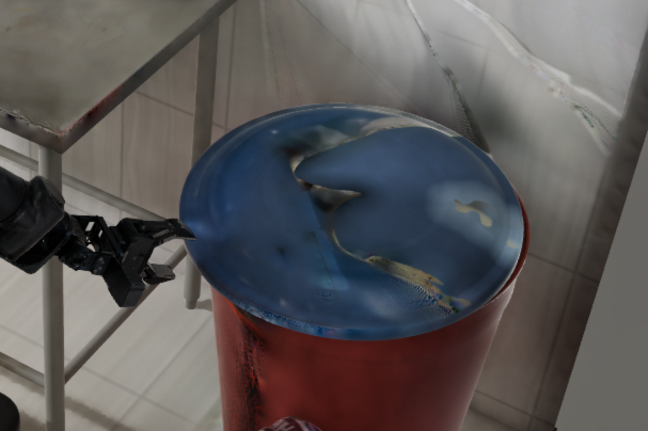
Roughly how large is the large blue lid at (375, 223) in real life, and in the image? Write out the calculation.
Physical size ≈ 57.5 cm
Opposite edges: (179, 202), (522, 240)
Size in the image = √((522 − 179)² + (240 − 202)²) = 345 px
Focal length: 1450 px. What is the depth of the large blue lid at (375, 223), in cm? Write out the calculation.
Distance = focal length × physical size ÷ size in the image = 1450 × 57.5 ÷ 345 = 241.7 cm
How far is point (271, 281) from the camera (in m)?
2.292
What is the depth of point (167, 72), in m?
2.968
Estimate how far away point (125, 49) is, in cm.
245.8
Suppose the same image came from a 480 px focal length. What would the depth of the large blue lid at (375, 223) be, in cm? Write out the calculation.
Distance = focal length × physical size ÷ size in the image = 480 × 57.5 ÷ 345 = 80.0 cm
